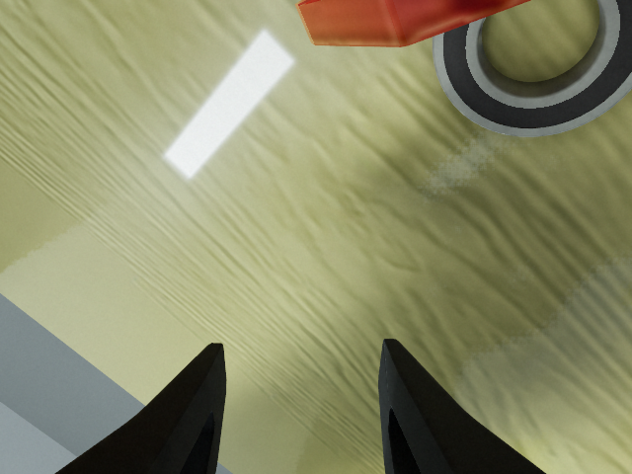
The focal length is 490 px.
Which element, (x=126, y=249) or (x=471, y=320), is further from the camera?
(x=126, y=249)

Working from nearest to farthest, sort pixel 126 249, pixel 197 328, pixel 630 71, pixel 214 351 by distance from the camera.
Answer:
pixel 214 351
pixel 630 71
pixel 126 249
pixel 197 328

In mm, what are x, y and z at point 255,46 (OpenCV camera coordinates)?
(-21, -66, 169)

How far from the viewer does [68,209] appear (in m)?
0.259

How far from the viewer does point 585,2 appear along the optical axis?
13.0 centimetres

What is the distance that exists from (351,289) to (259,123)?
86 millimetres

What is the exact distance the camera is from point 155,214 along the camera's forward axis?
0.781ft

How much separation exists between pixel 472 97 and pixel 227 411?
27.1 cm

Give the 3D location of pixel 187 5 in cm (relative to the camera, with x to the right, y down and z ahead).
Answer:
(-4.5, -8.0, 16.8)

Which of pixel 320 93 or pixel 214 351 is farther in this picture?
pixel 320 93

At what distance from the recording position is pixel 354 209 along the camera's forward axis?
0.196 metres

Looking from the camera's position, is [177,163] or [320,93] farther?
[177,163]

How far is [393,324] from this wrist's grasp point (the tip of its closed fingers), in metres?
0.123

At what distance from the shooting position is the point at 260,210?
0.213 meters

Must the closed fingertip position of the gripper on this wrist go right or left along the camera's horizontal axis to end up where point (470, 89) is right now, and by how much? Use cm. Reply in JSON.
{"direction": "right", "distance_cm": 4.8}

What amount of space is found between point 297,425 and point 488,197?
20.7cm

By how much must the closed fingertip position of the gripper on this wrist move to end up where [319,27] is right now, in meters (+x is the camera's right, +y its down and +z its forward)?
(0.004, -0.079, 0.003)

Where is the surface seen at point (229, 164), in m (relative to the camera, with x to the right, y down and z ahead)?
(-0.036, -0.030, 0.204)

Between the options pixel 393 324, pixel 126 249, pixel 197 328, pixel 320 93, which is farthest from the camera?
pixel 197 328

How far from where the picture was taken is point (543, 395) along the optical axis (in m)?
0.222

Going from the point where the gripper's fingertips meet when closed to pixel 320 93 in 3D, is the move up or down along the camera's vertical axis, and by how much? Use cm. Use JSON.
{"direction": "up", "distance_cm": 7.9}

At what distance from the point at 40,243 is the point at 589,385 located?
29.7 cm

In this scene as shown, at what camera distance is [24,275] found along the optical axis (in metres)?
0.316

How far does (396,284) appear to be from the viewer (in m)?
0.212

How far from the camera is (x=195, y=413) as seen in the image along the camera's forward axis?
0.277 feet

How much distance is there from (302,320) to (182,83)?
127 millimetres

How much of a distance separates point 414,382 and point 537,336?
0.141 metres
